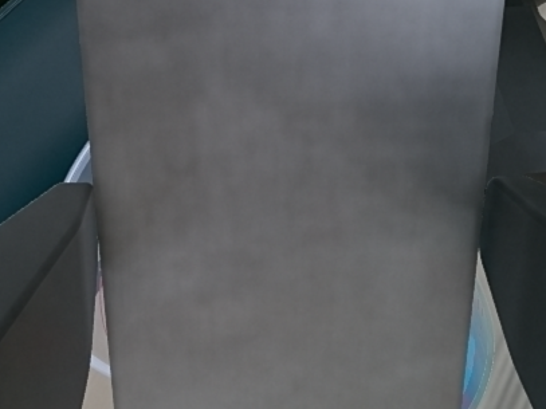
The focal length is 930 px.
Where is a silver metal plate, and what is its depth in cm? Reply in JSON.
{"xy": [321, 101], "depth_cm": 10.0}
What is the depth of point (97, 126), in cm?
10.2
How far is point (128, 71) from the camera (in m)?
0.099
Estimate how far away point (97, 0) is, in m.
0.096
